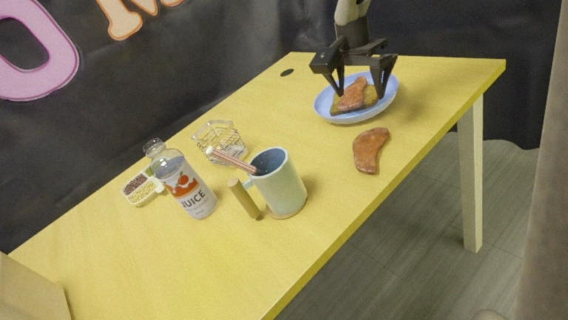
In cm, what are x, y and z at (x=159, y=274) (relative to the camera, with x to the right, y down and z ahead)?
(-24.4, 22.4, 58.1)

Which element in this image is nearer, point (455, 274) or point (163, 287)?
point (163, 287)

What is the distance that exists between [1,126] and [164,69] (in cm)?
53.7

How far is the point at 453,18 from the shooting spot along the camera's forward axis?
3.900 ft

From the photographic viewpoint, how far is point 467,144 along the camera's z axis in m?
0.79

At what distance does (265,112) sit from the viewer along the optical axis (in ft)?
3.04

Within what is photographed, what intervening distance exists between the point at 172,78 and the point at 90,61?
27.7cm

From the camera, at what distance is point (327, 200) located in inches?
21.79

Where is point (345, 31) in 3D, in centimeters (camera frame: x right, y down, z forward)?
(10.5, -22.1, 51.2)

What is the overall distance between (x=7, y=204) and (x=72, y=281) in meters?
0.54

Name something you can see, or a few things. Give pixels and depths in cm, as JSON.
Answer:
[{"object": "juice bottle", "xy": [197, 199], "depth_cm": 62.6}, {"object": "pale green cup", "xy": [280, 178], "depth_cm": 50.7}, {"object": "brown meat slice", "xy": [359, 85], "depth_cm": 75.1}, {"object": "wire container", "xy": [232, 148], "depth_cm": 82.7}, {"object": "steak", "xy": [379, 135], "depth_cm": 61.1}]

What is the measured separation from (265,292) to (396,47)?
53.39 inches

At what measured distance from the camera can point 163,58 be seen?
112.0 cm

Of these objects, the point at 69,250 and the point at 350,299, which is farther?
the point at 350,299

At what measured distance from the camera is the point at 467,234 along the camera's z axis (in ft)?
3.41

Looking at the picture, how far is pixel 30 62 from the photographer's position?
0.91 m

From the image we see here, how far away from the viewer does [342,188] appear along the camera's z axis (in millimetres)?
561

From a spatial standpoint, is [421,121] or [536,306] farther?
[421,121]
